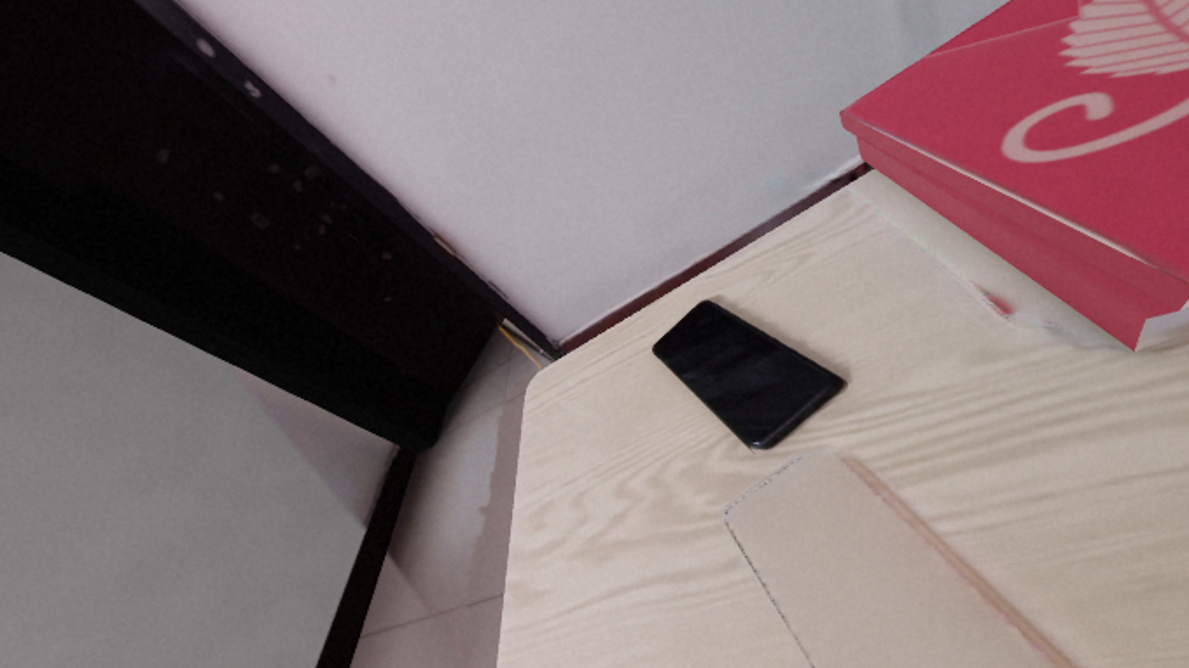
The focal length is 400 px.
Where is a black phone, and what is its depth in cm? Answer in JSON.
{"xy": [747, 394], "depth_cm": 31.1}
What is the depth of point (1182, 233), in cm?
16.9
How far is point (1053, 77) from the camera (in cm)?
25.0
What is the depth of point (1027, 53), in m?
0.274
